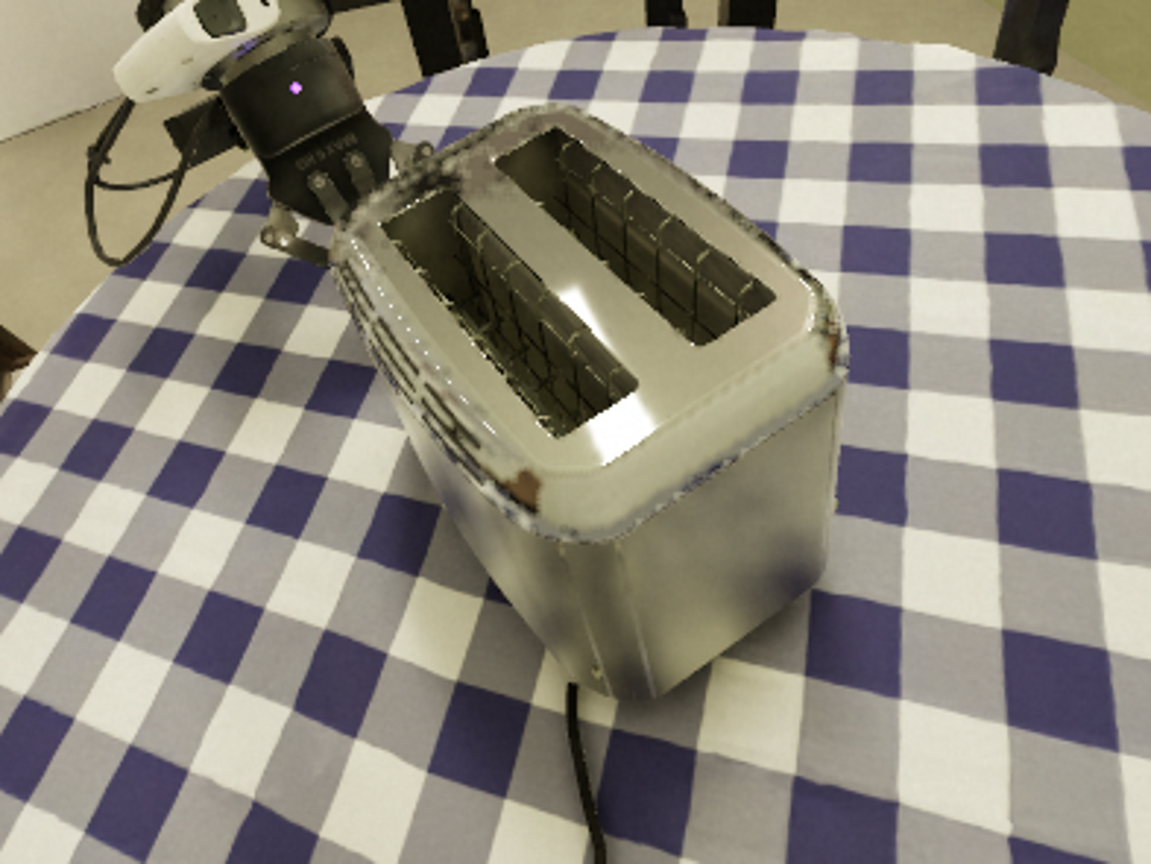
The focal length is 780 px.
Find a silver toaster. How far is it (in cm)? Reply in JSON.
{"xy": [666, 467], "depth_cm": 24.7}
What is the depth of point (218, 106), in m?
0.46
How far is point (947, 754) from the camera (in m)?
0.34
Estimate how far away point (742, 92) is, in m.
0.63
